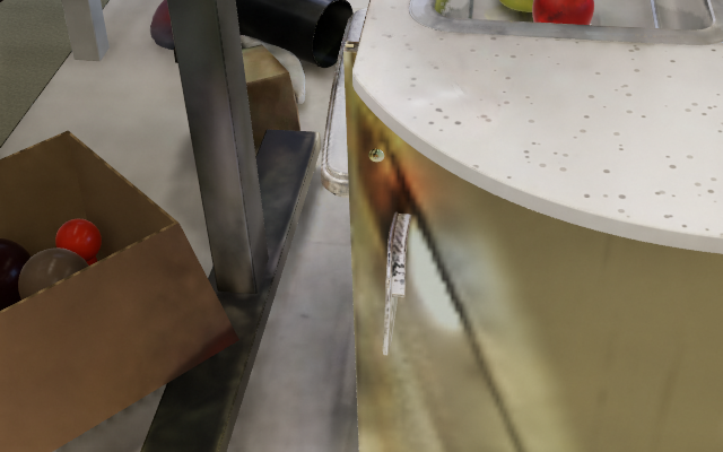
### So is the spot at (x=7, y=151) further from the camera than 200 cm, would you say? (yes/no)
no

### Let me know the depth of the spot at (x=662, y=7). Measure in cm. No need to be exact. Number only.
72

### Estimate how far from the lens the spot at (x=546, y=324) is. Measure in cm. No need to be exact. Number only.
70

